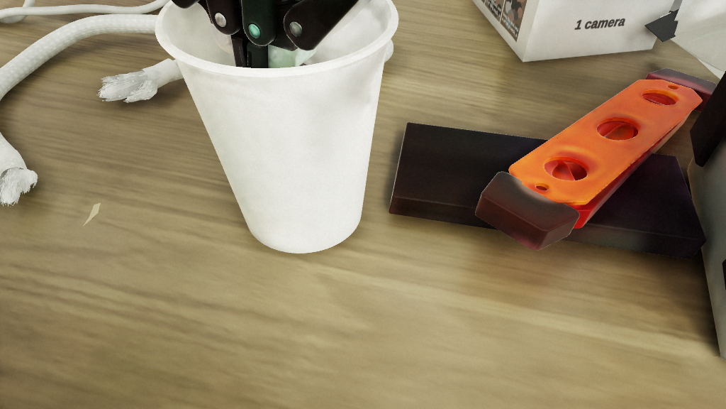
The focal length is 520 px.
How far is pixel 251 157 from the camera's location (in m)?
0.21

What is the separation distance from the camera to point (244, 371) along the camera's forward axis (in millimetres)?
214

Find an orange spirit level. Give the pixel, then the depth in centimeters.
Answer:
[522, 205], 23.1 centimeters

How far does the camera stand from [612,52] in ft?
1.32

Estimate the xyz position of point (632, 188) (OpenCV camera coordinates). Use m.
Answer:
(0.143, -0.008, 0.275)

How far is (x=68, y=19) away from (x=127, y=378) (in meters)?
0.33

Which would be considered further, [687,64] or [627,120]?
[687,64]

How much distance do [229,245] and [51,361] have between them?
8.8 cm

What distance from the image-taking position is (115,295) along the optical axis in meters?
0.24

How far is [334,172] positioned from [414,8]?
0.28 m

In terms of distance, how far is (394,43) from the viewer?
40.5 cm

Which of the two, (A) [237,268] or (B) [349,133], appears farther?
(A) [237,268]

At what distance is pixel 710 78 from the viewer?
1.262 feet

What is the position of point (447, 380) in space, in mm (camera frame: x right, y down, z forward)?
(35, 72, 214)

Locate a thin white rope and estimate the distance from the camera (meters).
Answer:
(32,11), 0.397 meters

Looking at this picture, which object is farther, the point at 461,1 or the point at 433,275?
the point at 461,1

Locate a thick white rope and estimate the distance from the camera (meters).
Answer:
(137, 23), 0.371 meters

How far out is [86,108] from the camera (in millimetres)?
334

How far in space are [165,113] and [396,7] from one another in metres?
0.22

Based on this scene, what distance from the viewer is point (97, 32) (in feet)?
1.23
